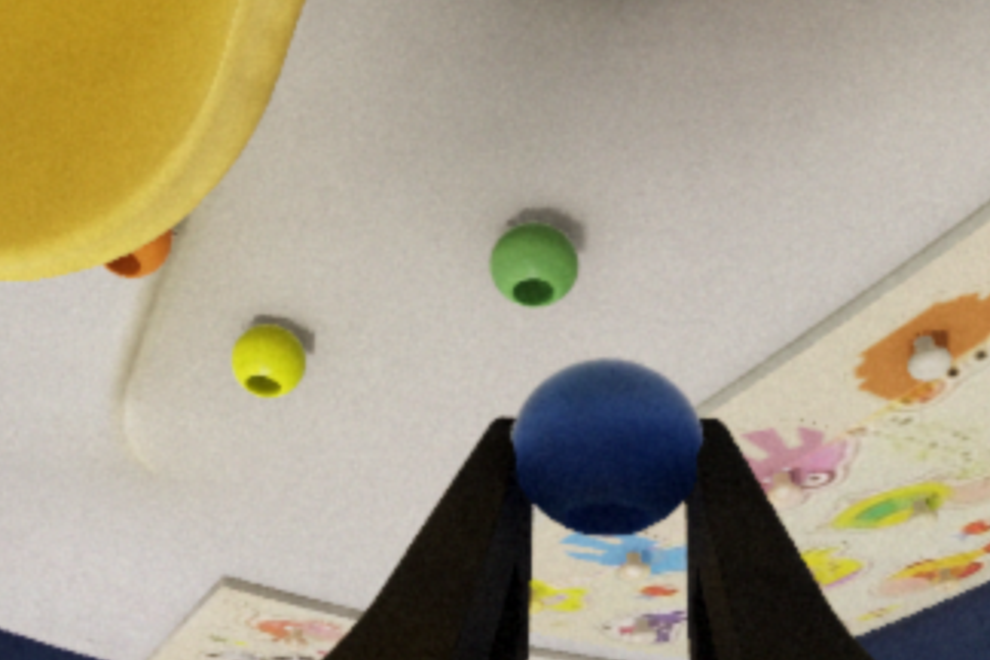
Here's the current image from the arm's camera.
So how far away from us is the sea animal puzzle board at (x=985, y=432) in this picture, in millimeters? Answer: Depth: 265 millimeters.
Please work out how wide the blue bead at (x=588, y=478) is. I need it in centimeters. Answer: My estimate is 1.7 centimeters.
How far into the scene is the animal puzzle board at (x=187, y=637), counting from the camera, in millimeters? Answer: Close to 398 millimeters.
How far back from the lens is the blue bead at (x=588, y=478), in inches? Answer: It's roughly 3.1 inches from the lens.
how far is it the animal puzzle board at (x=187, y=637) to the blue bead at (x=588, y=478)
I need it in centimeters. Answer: The distance is about 42.3 centimeters.
